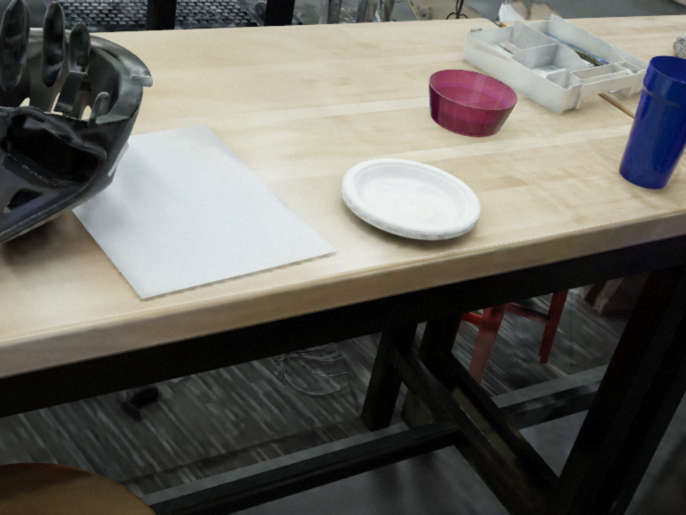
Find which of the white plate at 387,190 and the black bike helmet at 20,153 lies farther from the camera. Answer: white plate
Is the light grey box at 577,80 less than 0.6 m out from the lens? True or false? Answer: false
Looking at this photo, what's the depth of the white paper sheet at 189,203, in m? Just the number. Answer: 1.000
